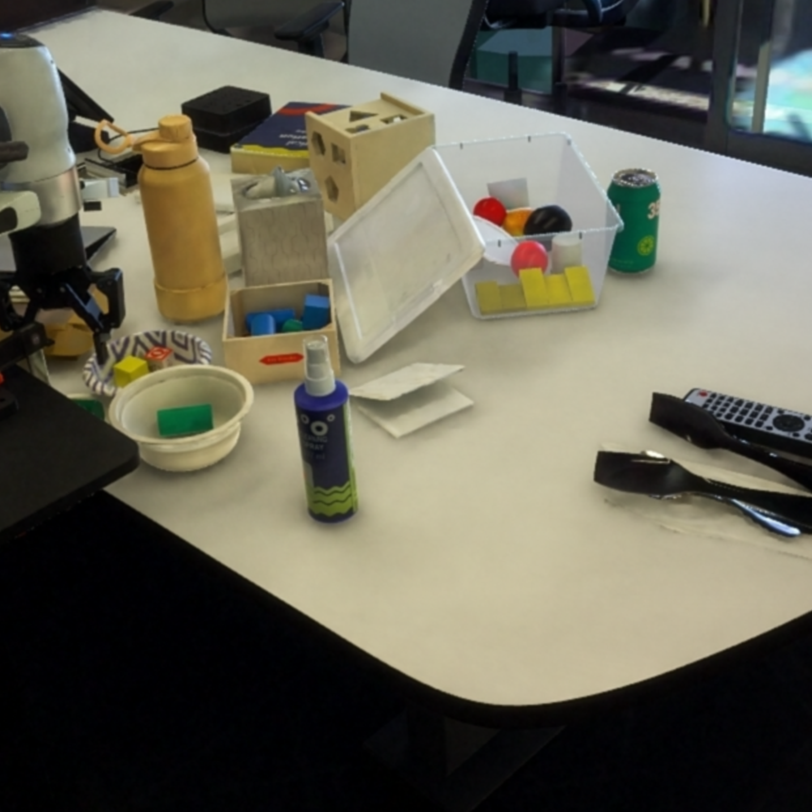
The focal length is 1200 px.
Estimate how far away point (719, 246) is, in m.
1.563
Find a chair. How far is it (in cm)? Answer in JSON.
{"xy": [398, 21], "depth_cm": 255.0}
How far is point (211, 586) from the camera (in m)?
2.249
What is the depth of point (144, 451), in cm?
125.0
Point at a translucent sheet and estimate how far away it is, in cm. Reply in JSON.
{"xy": [714, 519], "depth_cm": 110.6}
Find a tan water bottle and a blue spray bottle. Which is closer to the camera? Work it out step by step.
Tan water bottle: at (200, 264), depth ≈ 150.6 cm
Blue spray bottle: at (331, 447), depth ≈ 111.6 cm
Compare the depths: 111.6 < 150.6
Closer to the camera: blue spray bottle
